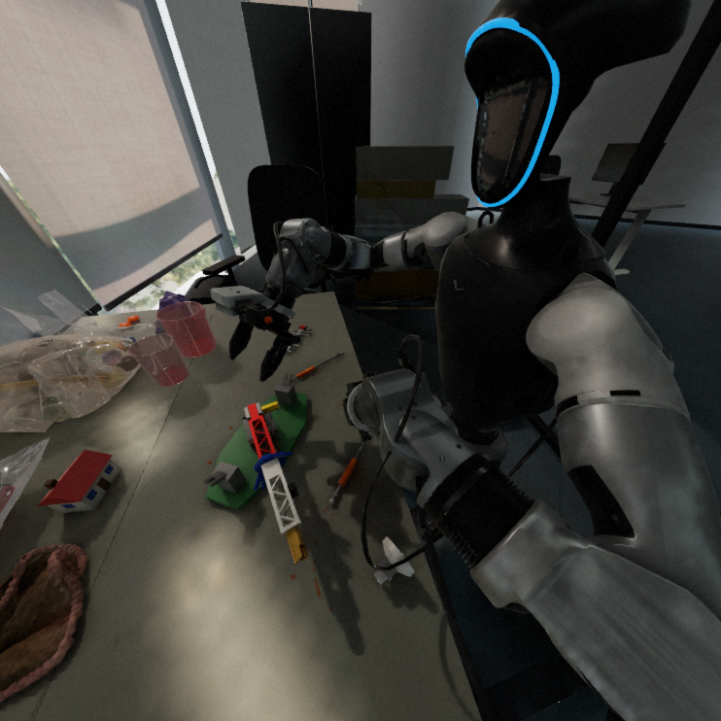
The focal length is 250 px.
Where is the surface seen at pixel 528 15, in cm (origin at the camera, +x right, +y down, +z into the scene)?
(10.7, -21.8, 16.3)

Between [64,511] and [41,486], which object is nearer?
[64,511]

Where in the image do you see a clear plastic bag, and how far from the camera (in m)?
(51, 364), 0.456 m

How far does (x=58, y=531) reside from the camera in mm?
352

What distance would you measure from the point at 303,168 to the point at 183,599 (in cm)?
158.8

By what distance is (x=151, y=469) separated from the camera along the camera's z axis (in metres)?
0.419

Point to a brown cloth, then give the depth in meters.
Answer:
[17, 659], 0.253 meters

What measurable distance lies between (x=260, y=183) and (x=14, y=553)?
1596 millimetres

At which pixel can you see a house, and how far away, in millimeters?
[68, 489], 350 millimeters

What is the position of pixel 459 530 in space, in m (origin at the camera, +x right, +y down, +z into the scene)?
(0.060, 0.104, 0.152)

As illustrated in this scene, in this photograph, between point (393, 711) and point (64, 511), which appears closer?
point (393, 711)

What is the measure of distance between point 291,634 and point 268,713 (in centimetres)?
5.2

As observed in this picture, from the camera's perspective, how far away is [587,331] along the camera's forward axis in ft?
0.608

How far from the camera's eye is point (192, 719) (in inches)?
9.07

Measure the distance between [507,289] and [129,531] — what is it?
1.866ft

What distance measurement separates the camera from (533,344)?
8.67 inches

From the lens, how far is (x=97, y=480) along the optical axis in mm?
380

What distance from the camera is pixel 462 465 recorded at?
16.7cm

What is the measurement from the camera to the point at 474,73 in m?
0.225
